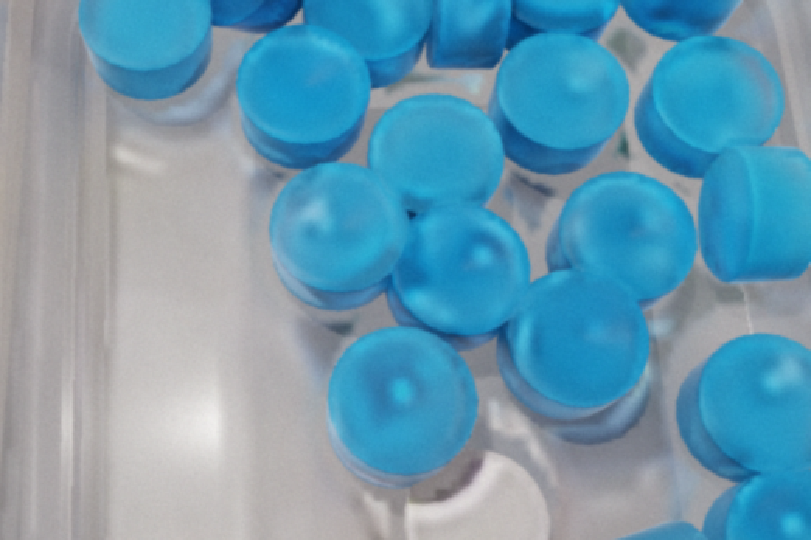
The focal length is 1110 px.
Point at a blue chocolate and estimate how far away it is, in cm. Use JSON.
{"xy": [570, 115], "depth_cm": 15.3}
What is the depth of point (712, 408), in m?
0.14
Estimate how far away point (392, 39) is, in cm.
15.6
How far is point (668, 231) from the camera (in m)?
0.15
